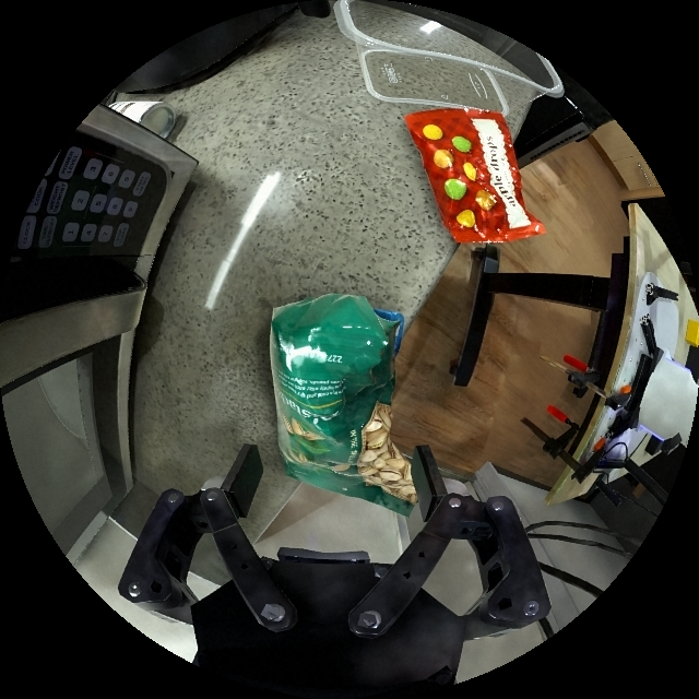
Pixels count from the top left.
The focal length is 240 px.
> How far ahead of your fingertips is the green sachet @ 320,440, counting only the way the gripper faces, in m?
around 0.023 meters
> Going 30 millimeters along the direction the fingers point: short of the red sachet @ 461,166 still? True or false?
true
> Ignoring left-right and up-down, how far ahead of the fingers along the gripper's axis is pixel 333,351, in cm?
around 1.3 centimeters
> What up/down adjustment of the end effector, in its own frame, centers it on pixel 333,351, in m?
up: 0.055 meters
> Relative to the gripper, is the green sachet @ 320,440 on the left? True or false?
true
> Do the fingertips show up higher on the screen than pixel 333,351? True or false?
false
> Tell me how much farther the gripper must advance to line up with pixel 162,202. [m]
around 0.033 meters
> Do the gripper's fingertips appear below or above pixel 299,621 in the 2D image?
above
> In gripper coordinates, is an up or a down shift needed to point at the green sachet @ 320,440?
down
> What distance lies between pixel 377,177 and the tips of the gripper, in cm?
around 20.1 centimeters
